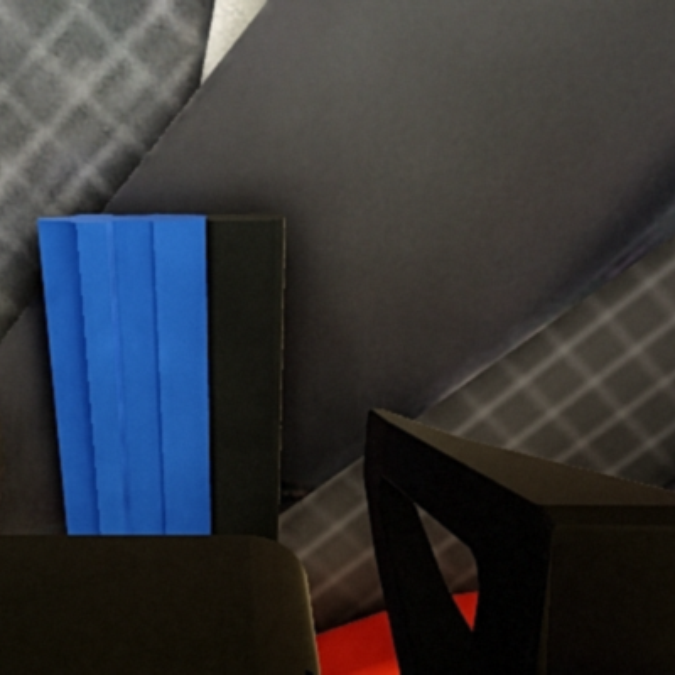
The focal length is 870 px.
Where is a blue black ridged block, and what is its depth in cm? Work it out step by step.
Pixel: (188, 363)
Endpoints: (52, 377), (281, 377)
Size in pixels = 281 - 52 = 229 px
Actual size ≈ 4.2 cm
Distance from the camera = focal length * actual size / size in pixels = 870 * 4.2 / 229 = 16.0 cm
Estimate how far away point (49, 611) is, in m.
0.07
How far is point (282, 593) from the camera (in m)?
0.07
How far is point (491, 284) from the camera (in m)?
0.16
